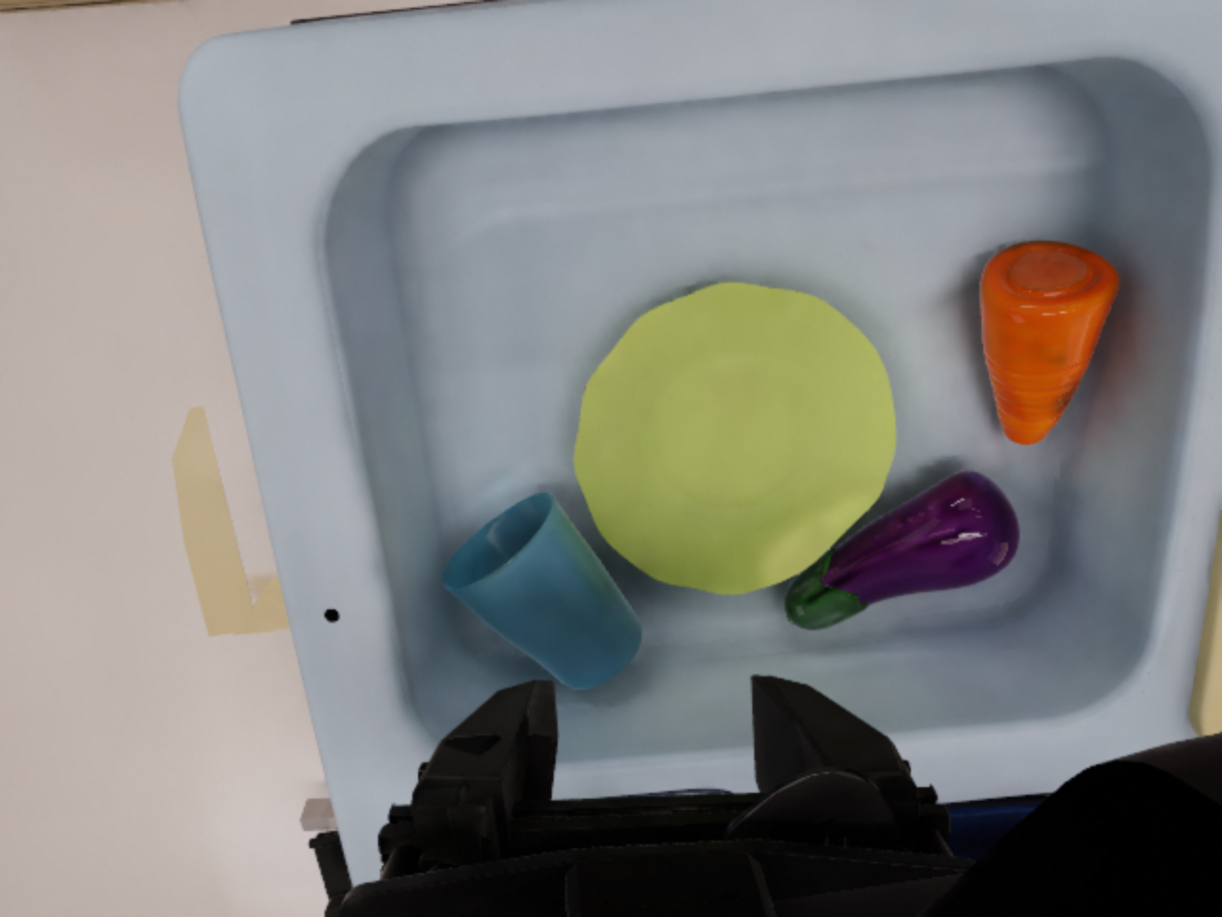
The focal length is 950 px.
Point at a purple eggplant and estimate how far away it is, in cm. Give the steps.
Location: (884, 556)
Edge pixels: (800, 628), (1009, 502)
Size in pixels = √((1009 - 800)² + (628 - 502)²) = 244 px
Real size ≈ 6.5 cm
Depth = focal length · real size / size in pixels = 950 · 6.5 / 244 = 25.3 cm
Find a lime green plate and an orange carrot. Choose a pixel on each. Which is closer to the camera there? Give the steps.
Lime green plate: pixel (757, 390), depth ≈ 25.4 cm
Orange carrot: pixel (1060, 325), depth ≈ 21.9 cm
Compare the depths: 21.9 < 25.4
Closer to the camera: orange carrot
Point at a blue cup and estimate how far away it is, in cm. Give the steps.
Location: (571, 618)
Edge pixels: (487, 525), (602, 683)
Size in pixels = √((602 - 487)² + (683 - 525)²) = 195 px
Real size ≈ 5.5 cm
Depth = focal length · real size / size in pixels = 950 · 5.5 / 195 = 26.8 cm
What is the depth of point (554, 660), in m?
0.254
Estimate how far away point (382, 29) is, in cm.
18.2
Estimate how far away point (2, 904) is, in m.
0.461
